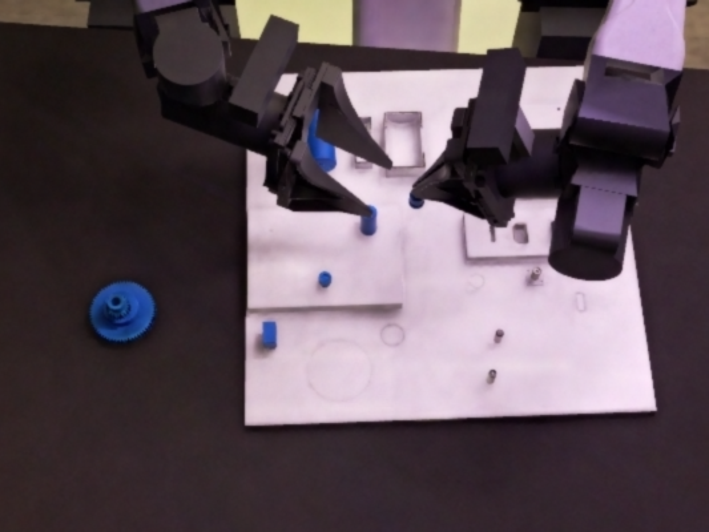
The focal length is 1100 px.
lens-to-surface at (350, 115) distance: 0.98 m
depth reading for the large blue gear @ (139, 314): 1.07 m
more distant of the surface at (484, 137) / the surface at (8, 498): The surface at (8, 498)
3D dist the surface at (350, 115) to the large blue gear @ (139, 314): 0.29 m
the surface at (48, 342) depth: 1.07 m
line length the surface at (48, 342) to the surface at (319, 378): 0.27 m
